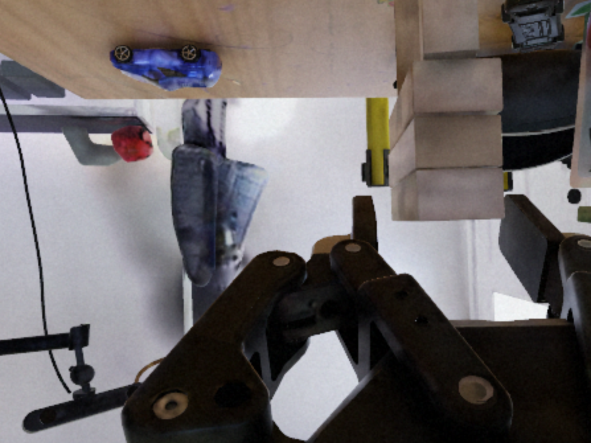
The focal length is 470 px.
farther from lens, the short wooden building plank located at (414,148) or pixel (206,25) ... Pixel (206,25).
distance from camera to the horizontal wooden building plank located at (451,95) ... 12.4 cm.
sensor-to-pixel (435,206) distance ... 12.8 cm.
